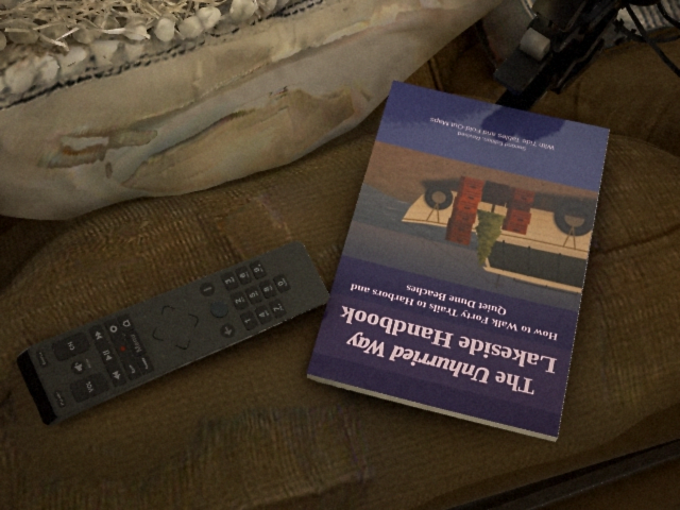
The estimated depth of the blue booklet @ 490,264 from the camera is 69.8 centimetres.
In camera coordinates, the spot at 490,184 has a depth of 72.7 centimetres.
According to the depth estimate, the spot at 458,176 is 72.9 centimetres from the camera.
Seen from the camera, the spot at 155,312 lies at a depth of 63.7 centimetres.
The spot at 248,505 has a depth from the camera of 63.8 centimetres.
